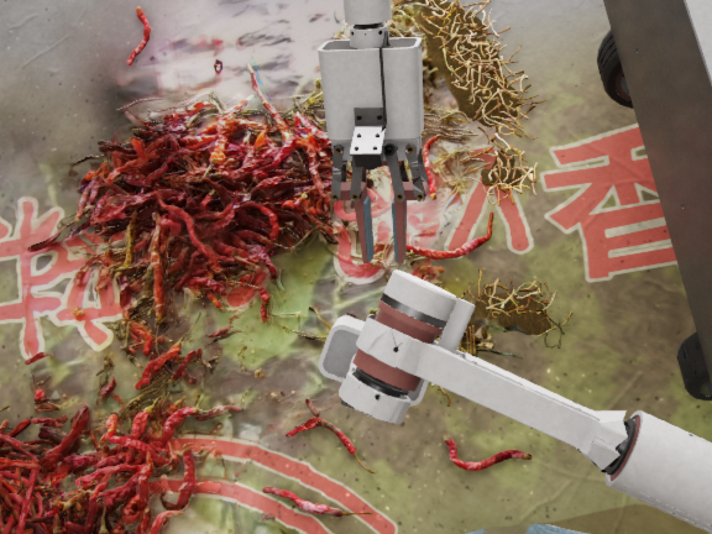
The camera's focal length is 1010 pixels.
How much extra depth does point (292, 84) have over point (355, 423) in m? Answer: 0.18
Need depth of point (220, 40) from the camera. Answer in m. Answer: 1.34
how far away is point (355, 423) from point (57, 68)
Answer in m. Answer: 0.62
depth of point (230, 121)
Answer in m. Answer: 1.25
